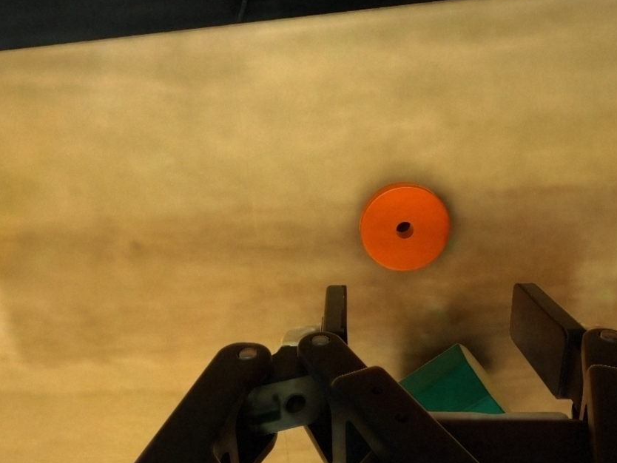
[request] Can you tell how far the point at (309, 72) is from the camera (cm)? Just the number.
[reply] 18.1
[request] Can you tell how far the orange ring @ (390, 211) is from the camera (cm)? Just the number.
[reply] 18.4
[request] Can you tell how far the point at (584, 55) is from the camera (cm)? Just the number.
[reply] 17.3
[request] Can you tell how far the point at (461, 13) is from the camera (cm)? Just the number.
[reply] 17.2
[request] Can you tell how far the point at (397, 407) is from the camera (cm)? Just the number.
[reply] 8.4
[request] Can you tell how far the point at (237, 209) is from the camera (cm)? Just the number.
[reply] 19.9
